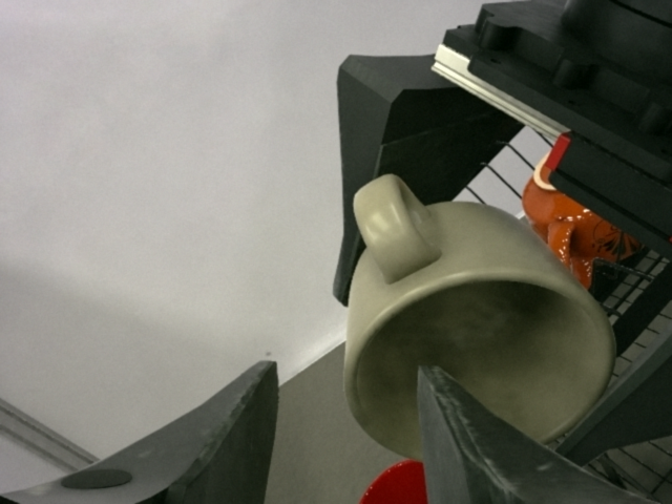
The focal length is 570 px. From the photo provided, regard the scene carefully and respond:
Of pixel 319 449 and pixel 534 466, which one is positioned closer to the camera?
pixel 534 466

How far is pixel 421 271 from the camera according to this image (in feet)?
0.439

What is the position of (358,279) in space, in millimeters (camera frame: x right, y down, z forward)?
(6, 8, 159)

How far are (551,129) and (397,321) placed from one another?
90 mm

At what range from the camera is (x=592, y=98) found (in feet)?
0.390

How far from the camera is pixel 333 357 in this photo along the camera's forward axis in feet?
2.686

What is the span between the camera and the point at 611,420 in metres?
0.128

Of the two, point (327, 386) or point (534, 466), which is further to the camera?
point (327, 386)

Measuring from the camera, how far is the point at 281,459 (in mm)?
738

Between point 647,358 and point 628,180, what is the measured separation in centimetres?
3.9

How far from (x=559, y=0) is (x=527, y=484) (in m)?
0.137

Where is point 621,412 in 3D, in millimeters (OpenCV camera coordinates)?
(63, 35, 126)

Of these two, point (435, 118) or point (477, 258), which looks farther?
point (435, 118)

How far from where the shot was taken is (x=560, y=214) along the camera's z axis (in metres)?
0.349

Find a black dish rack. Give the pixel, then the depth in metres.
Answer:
(647, 308), 0.270 metres

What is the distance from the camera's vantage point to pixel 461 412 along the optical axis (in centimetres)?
10.3

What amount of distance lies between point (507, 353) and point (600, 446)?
2.07 inches

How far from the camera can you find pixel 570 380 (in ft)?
0.518
